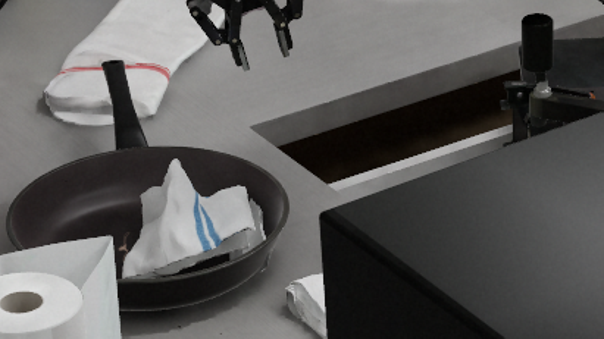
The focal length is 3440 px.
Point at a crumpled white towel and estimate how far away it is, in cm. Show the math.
Position in the image: (177, 206)
Opposite edges: (172, 160), (196, 263)
Span in pixels = √((196 - 172)² + (263 - 160)²) = 106 px
Actual span ≈ 12.3 cm
Distance = focal length × actual span / span in pixels = 3440 × 12.3 / 106 = 399.2 cm
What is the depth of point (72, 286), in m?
3.199
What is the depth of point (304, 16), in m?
4.352
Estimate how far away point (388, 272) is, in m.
2.074
